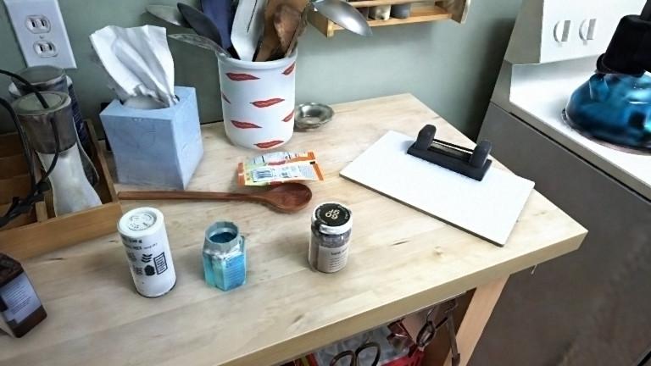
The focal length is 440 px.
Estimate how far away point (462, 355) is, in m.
0.931
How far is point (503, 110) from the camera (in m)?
1.095
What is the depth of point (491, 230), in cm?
68.3
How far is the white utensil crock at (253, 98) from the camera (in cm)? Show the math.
True size ≈ 13.3 cm
Edges: (221, 98), (293, 99)
Apparent size = √((293 − 221)² + (99 − 98)²) = 72 px
Distance = focal length × true size ÷ apparent size = 440 × 13.3 ÷ 72 = 81.3 cm
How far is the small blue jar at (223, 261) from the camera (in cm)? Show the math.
True size ≈ 9.1 cm
Edges: (223, 221), (223, 291)
Apparent size = 291 − 221 = 70 px
Distance = focal length × true size ÷ apparent size = 440 × 9.1 ÷ 70 = 57.2 cm
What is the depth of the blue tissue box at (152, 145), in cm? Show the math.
True size ≈ 14.8 cm
Edges: (146, 95), (158, 187)
Apparent size = √((158 − 146)² + (187 − 95)²) = 93 px
Distance = focal length × true size ÷ apparent size = 440 × 14.8 ÷ 93 = 70.0 cm
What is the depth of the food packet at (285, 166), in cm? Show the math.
True size ≈ 13.7 cm
Edges: (238, 170), (317, 165)
Apparent size = √((317 − 238)² + (170 − 165)²) = 79 px
Distance = focal length × true size ÷ apparent size = 440 × 13.7 ÷ 79 = 76.3 cm
